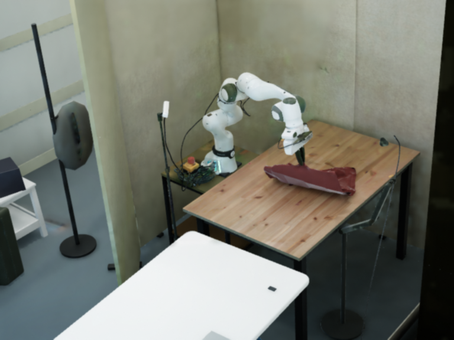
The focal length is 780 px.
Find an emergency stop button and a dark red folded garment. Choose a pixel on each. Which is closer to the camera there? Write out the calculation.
Emergency stop button: pixel (193, 166), depth ≈ 458.0 cm
Dark red folded garment: pixel (305, 174), depth ≈ 394.6 cm
Comparison: 394.6 < 458.0
Closer to the camera: dark red folded garment
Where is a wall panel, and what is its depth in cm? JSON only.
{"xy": [126, 267], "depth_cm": 417.0}
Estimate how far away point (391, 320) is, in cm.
428.5
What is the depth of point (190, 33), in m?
4.746
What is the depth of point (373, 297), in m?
4.455
